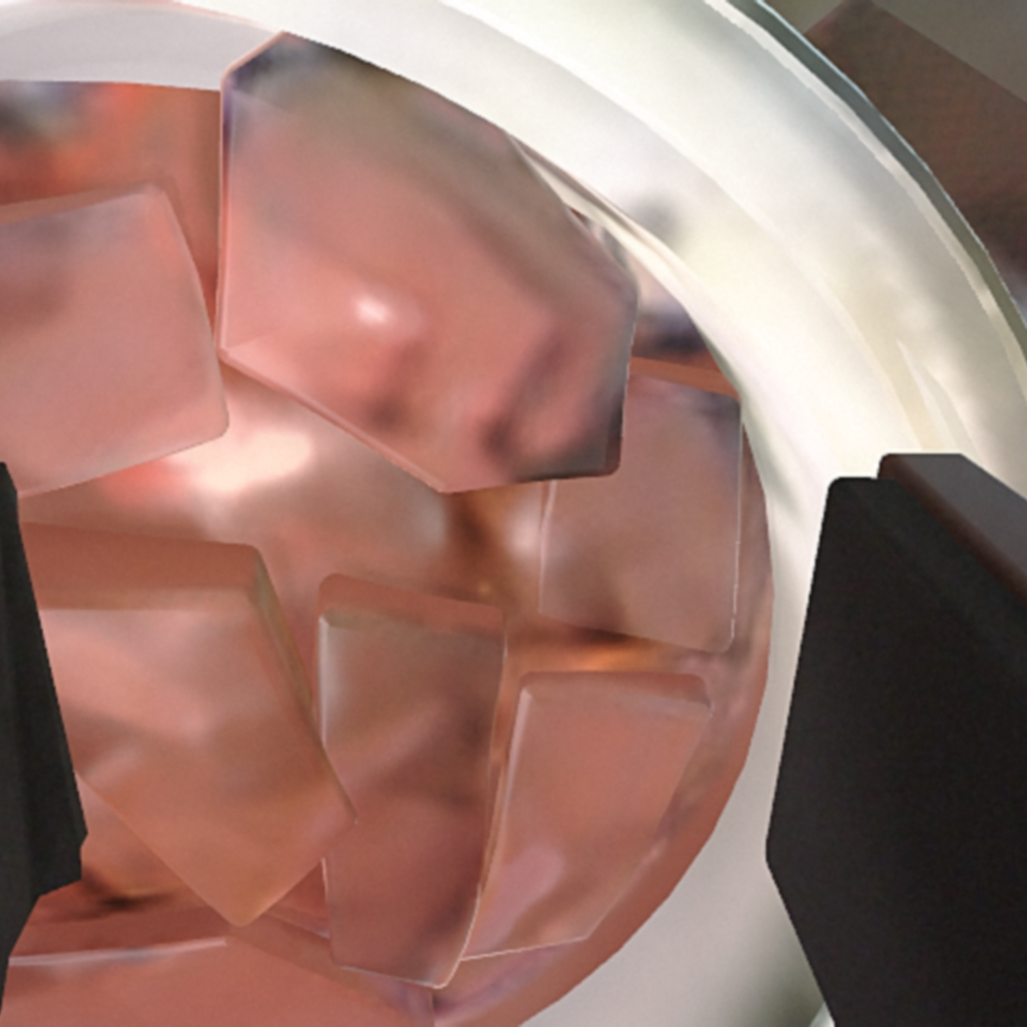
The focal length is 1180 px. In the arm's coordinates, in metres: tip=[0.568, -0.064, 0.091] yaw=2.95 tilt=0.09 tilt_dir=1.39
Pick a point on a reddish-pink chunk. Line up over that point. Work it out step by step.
Reddish-pink chunk: at (411, 319)
Spot straight below the gripper: (412, 376)
Error right in the picture ≈ 0.000 m
Error up in the picture ≈ 0.005 m
Picture right, in the arm's axes = (cos(yaw), sin(yaw)) = (cos(2.95), sin(2.95)) = (-0.982, 0.190)
Picture up, in the arm's axes = (-sin(yaw), cos(yaw)) = (-0.190, -0.982)
Move = error right × picture right + error up × picture up = 0.000 × (-0.982, 0.190) + 0.005 × (-0.190, -0.982) = (-0.001, -0.005) m
Goal = tip + move = (0.568, -0.064) + (-0.001, -0.005) = (0.567, -0.069) m
Length of the move = √((-0.001)² + (-0.005)²) = 0.005 m
Already lined up (within 0.02 m)? 0.005 < 0.02, so yes
